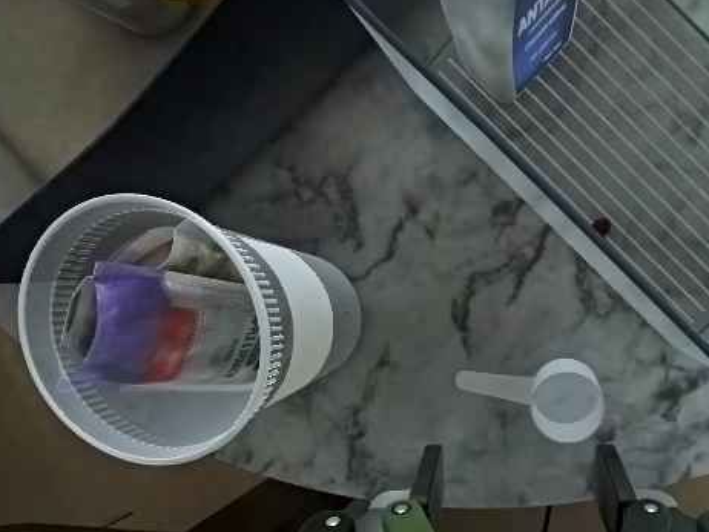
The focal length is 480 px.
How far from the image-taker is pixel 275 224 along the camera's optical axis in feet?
1.239

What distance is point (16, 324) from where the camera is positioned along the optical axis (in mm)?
461

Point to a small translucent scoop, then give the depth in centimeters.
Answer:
(579,408), 24.1 centimeters

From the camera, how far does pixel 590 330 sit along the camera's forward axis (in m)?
0.284

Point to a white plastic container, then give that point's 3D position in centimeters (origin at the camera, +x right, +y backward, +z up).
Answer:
(295, 304), at (-2.1, -25.6, -2.4)

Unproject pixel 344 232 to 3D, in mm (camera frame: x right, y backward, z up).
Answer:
(4, -357, 16)

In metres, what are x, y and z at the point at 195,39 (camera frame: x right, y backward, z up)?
(-0.055, -0.259, 0.089)

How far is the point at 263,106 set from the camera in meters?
0.335

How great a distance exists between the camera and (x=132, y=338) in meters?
0.263

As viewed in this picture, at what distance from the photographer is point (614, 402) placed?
27.3 centimetres

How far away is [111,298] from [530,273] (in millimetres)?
221

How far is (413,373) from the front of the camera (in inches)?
13.06

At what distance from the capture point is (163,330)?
0.876 feet
